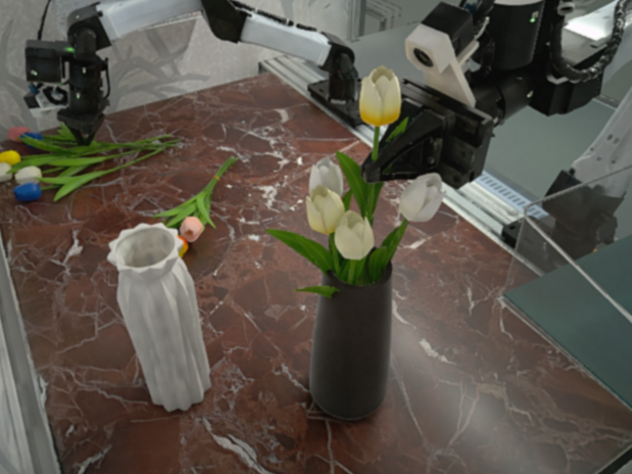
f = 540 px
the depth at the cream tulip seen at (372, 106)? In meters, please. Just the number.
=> 0.404
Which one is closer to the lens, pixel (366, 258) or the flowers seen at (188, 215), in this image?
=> pixel (366, 258)
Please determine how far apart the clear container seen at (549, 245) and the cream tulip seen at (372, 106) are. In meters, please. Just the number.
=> 0.168
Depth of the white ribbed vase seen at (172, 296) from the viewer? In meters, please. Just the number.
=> 0.544
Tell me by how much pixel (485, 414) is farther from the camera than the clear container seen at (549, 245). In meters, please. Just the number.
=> 0.364
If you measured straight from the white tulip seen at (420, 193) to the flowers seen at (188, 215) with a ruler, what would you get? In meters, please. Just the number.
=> 0.499
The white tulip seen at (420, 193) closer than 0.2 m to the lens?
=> No
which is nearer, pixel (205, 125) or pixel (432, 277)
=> pixel (432, 277)
